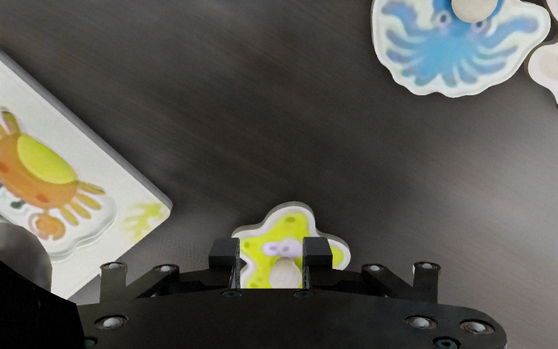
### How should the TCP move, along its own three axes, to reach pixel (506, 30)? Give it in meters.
0.074 meters to the right, 0.074 meters up, 0.009 meters forward.

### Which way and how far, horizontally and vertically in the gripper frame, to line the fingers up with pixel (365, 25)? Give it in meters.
0.030 meters to the right, 0.076 meters up.

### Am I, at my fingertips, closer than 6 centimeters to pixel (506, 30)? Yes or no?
No.

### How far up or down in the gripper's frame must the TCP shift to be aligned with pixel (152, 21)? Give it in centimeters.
7.7 centimeters up.

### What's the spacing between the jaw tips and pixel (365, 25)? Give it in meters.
0.083 meters.

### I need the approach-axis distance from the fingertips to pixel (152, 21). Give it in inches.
0.5 inches.

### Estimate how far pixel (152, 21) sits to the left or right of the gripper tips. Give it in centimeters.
3.8 centimeters to the left.

